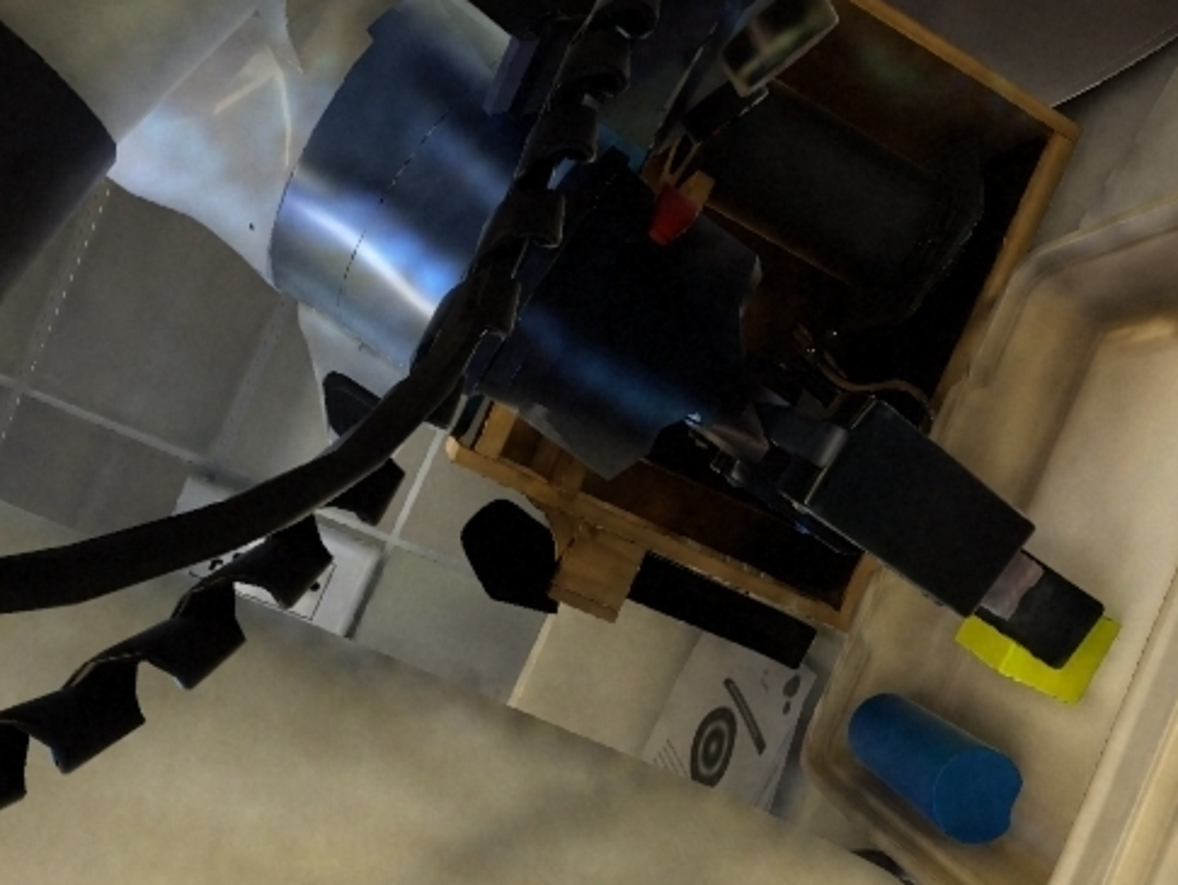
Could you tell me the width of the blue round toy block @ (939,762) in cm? 2.9
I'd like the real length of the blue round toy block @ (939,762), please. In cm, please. 6.3
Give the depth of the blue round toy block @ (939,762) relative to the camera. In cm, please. 26.3
